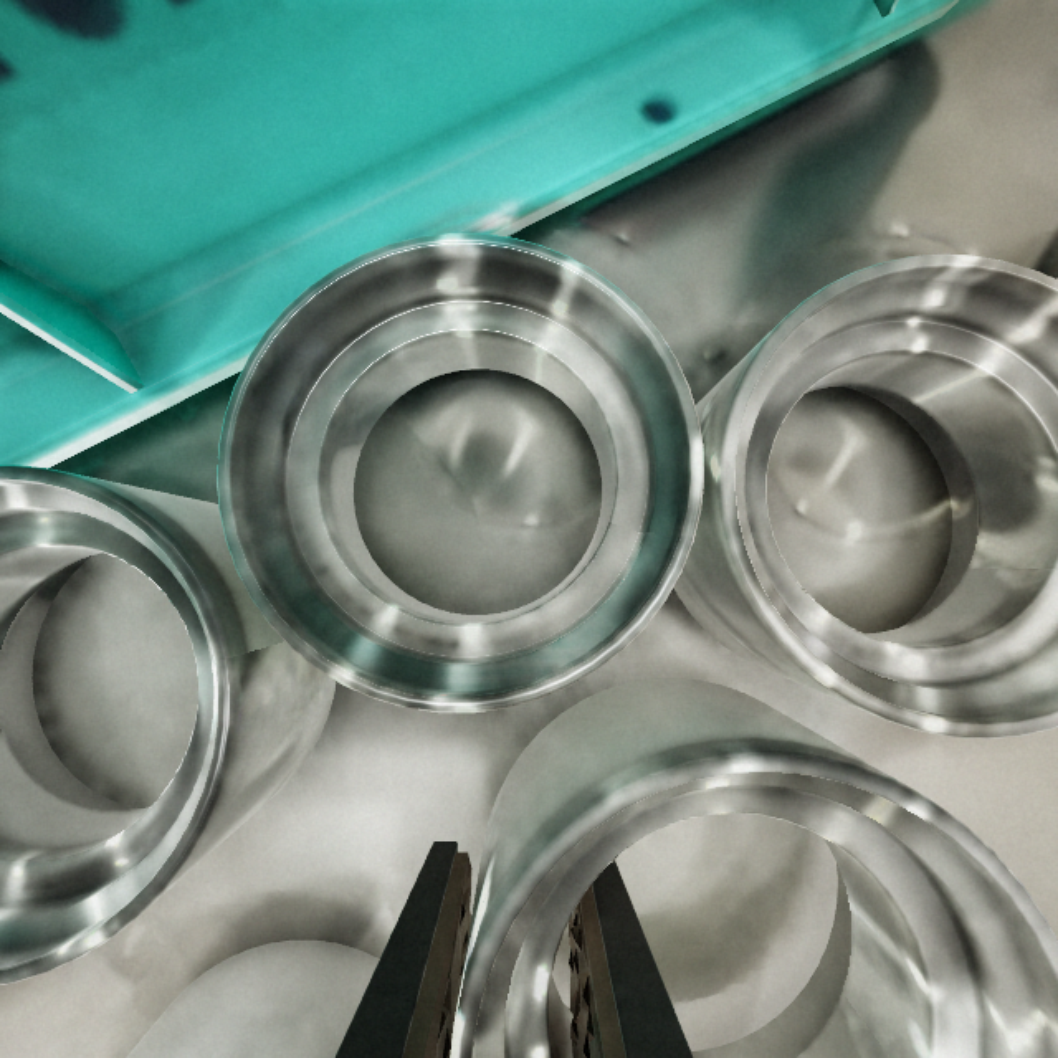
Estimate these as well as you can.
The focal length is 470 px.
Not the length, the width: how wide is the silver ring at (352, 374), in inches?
I'd say 2.9 inches.
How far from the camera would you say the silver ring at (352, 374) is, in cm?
It's roughly 8.2 centimeters from the lens.
